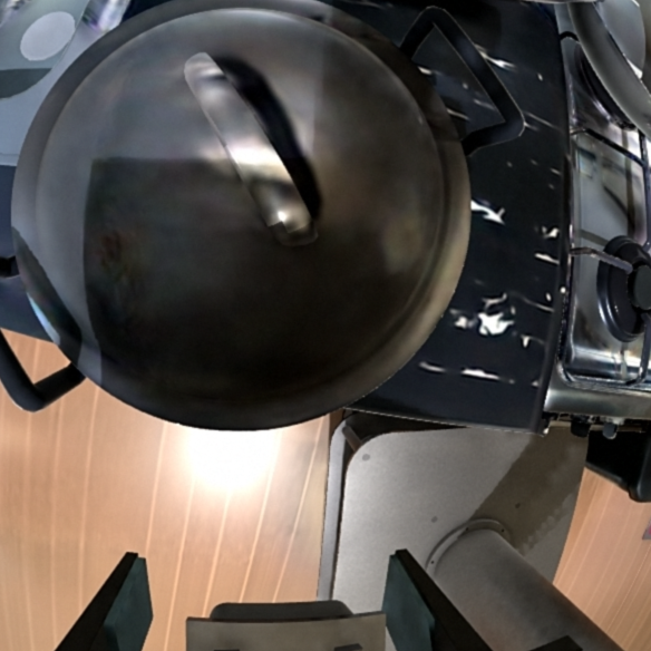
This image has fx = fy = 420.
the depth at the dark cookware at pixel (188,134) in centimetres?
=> 10.1 cm
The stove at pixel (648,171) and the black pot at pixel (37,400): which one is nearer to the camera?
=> The black pot
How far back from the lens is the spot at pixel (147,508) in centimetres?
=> 102.2 cm
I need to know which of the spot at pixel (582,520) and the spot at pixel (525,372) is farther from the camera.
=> The spot at pixel (582,520)
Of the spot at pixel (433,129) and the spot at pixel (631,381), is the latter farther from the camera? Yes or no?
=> Yes
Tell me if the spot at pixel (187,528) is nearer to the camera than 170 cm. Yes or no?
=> Yes
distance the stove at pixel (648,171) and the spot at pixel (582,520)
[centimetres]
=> 142.4 cm
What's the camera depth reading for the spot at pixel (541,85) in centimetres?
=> 28.2 cm
